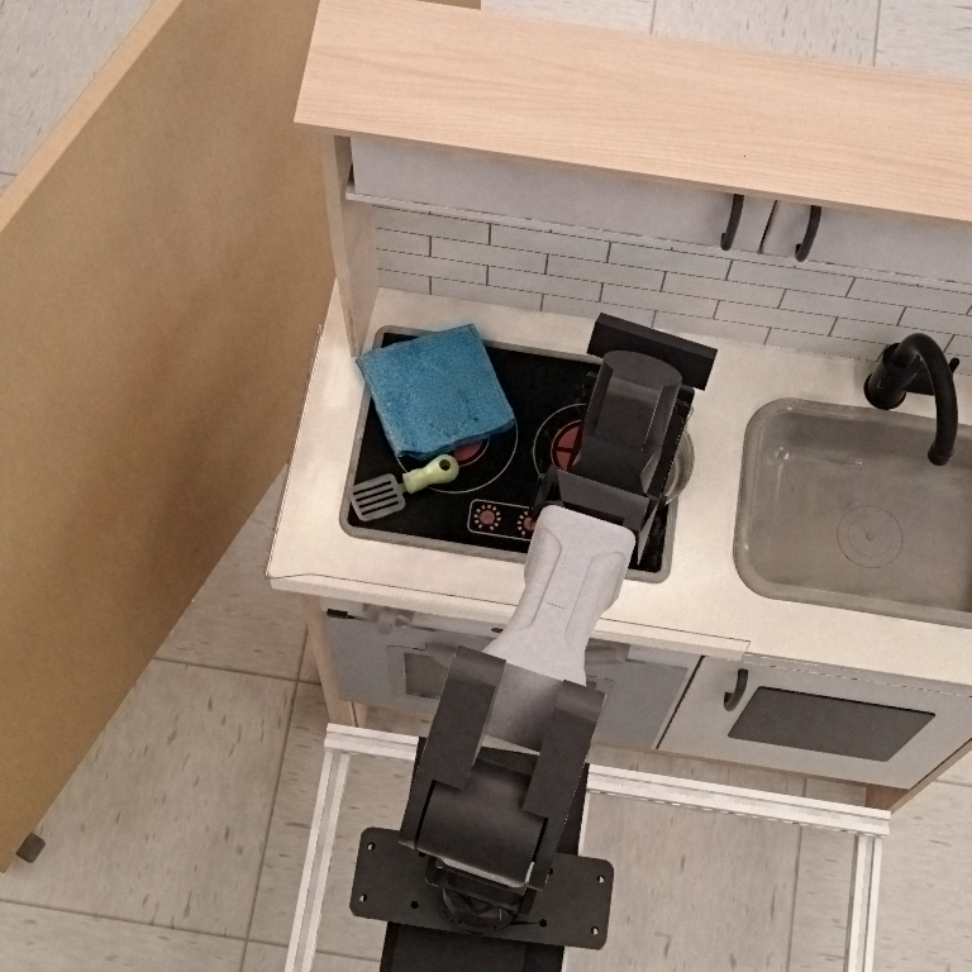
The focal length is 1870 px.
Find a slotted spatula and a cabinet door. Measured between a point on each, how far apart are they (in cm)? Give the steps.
Slotted spatula: pixel (428, 475), depth ≈ 156.8 cm
Cabinet door: pixel (795, 703), depth ≈ 169.5 cm
Difference across the image ≈ 38.8 cm
Depth difference = 169.5 - 156.8 = 12.7 cm
Straight-line distance = √(difference across the image² + depth difference²) = √(38.8² + 12.7²) = 40.8 cm
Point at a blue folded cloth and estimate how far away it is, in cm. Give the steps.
Pixel: (448, 381)
Opposite edges: (378, 415), (493, 369)
Apparent size = √((493 - 378)² + (415 - 369)²) = 124 px
True size ≈ 10.7 cm
Depth = focal length · true size / apparent size = 1870 · 10.7 / 124 = 161.4 cm
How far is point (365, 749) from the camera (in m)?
1.515
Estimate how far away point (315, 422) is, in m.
1.606
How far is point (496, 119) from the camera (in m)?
1.216
